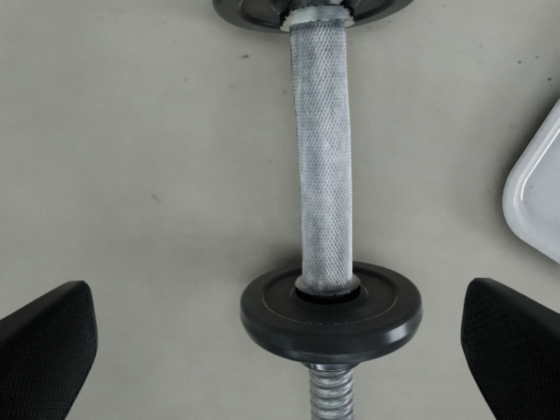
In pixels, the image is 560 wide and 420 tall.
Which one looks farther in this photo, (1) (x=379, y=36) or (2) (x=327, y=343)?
(1) (x=379, y=36)

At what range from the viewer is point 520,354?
0.098 metres

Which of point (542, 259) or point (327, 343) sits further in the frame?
point (542, 259)

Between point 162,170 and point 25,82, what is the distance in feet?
0.270

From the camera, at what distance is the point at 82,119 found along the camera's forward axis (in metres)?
0.250

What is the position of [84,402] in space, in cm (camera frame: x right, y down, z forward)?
(-12.1, 11.9, 28.7)

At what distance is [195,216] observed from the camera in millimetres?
270

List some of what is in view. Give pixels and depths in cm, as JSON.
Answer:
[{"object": "black plate", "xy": [361, 338], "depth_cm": 19.5}, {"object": "silver dumbbell bar", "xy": [315, 111], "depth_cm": 20.6}]

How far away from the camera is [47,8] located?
236 mm

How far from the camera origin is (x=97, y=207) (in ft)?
0.858

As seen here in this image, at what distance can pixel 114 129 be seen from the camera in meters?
0.253

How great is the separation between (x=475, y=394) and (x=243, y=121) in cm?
24.3

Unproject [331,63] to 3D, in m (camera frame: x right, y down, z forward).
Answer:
(0.022, -0.064, 0.202)

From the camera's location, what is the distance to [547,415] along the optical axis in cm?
8.9

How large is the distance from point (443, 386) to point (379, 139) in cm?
17.6

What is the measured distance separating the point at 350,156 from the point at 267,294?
0.275ft

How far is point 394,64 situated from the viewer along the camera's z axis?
264mm

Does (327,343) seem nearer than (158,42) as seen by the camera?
Yes
